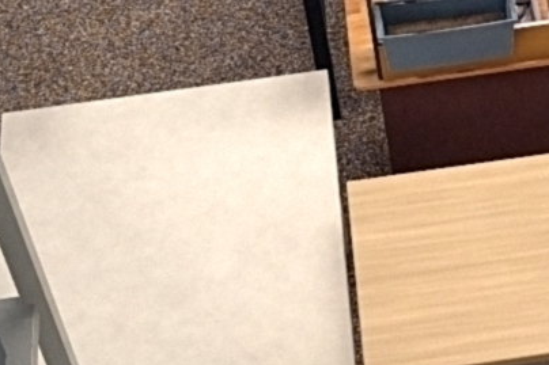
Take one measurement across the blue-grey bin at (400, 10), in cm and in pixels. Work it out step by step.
True span ≈ 25.3 cm
Edges: (377, 38), (517, 19)
Span in the image = √((517 - 377)² + (38 - 19)²) = 141 px
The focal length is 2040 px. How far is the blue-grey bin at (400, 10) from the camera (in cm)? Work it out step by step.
Depth = focal length × true span / span in the image = 2040 × 25.3 / 141 = 366.0 cm
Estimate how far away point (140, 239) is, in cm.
362.0
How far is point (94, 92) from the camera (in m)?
4.551
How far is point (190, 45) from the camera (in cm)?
463.6
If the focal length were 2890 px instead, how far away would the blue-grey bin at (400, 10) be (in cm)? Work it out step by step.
Depth = focal length × true span / span in the image = 2890 × 25.3 / 141 = 518.6 cm
